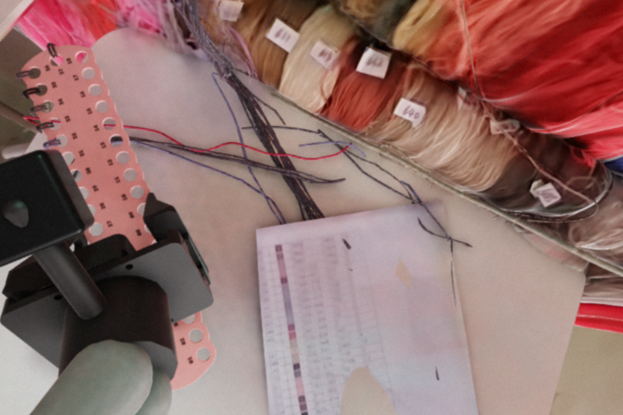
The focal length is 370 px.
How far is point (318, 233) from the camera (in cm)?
37.4
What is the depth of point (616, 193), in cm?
32.9
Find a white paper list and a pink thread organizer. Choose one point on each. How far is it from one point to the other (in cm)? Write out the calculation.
White paper list: pixel (403, 332), depth ≈ 37.9 cm
Pink thread organizer: pixel (64, 89), depth ≈ 31.4 cm
Gap in the image plane ≈ 38.1 cm
Depth gap = 37.9 - 31.4 = 6.5 cm
Distance = √(gap in the image plane² + depth gap²) = √(38.1² + 6.5²) = 38.7 cm
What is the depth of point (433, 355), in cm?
37.7
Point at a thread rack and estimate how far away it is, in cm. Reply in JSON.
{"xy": [576, 250], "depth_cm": 34.9}
